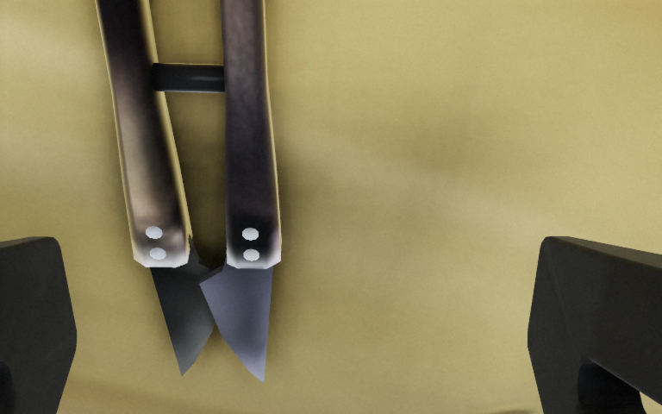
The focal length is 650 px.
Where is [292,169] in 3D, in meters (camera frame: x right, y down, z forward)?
(-0.006, -0.006, 0.105)

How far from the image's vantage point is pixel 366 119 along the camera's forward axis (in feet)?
0.325

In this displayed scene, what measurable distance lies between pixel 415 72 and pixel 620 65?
29 mm

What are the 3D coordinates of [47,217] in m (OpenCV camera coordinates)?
(-0.048, 0.002, 0.110)

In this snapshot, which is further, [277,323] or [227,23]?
[277,323]

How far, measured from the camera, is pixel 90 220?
0.111 meters

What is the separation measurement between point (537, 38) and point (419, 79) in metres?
0.017

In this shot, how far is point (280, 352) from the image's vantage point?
0.137 meters

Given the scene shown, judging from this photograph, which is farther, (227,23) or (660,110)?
(660,110)

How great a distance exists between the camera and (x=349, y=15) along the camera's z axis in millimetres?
88

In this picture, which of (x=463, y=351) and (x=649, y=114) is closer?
(x=649, y=114)

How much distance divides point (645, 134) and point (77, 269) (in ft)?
0.325

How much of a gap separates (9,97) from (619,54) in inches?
3.45

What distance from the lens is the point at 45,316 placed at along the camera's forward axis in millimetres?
67

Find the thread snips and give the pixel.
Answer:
(240,79)

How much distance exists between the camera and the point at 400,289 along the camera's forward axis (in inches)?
4.90

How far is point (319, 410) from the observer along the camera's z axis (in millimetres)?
152

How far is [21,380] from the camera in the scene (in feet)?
0.204
